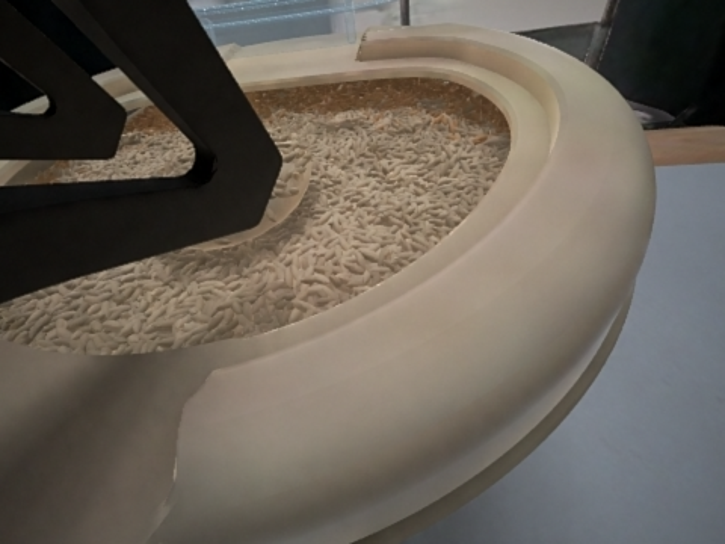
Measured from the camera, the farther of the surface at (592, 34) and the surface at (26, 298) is the surface at (592, 34).
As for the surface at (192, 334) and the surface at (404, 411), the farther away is the surface at (192, 334).
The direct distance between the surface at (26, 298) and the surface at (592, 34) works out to 183.5 centimetres.
